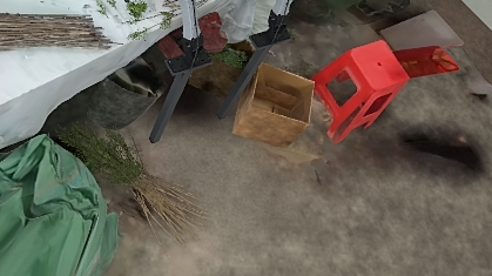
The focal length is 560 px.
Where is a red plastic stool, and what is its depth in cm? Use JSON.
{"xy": [361, 61], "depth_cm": 320.0}
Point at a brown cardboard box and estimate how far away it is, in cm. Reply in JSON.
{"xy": [267, 115], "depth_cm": 308.4}
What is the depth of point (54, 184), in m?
2.278
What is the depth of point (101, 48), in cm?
237.1
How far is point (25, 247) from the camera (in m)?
2.134
